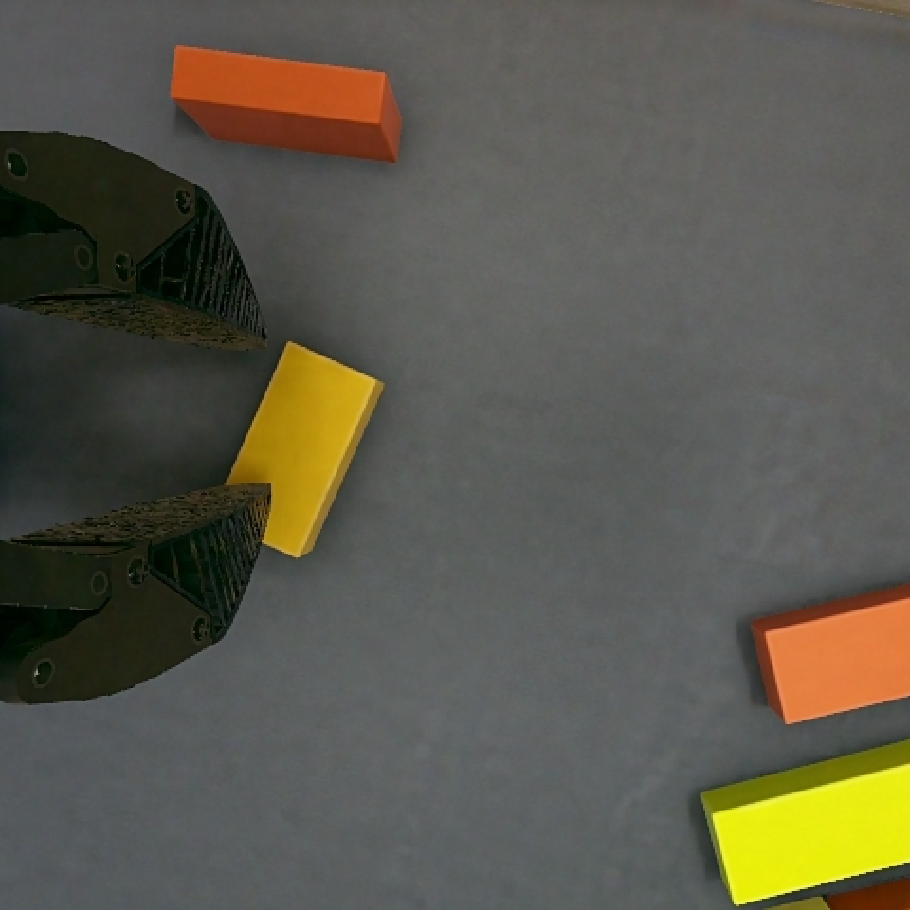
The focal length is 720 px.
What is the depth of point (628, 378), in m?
0.224
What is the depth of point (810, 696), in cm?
21.2
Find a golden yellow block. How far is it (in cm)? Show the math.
Pixel: (330, 408)
Edges: (249, 430), (345, 472)
Span in pixels = √((345 - 249)² + (472 - 430)²) = 105 px
Real span ≈ 3.0 cm
Depth = focal length · real span / span in pixels = 720 · 3.0 / 105 = 20.6 cm
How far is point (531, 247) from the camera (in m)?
0.223
